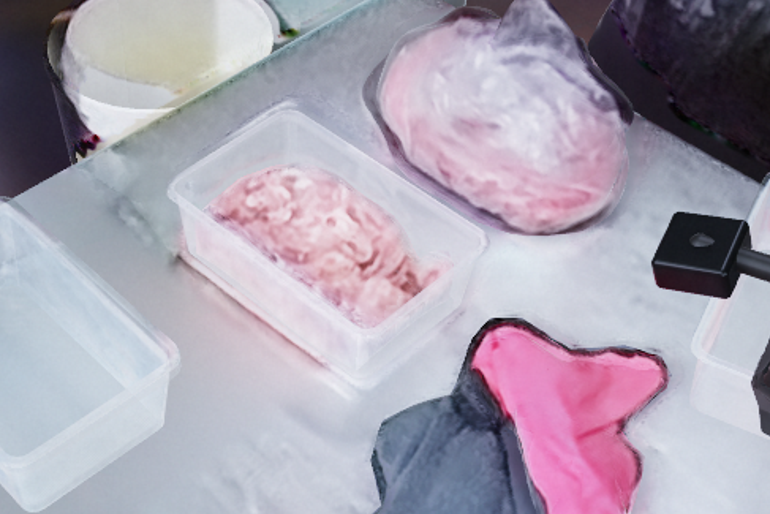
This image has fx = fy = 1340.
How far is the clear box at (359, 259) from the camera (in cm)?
92.8
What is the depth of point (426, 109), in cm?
95.2
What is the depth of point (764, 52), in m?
1.321
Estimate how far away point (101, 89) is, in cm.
195.5
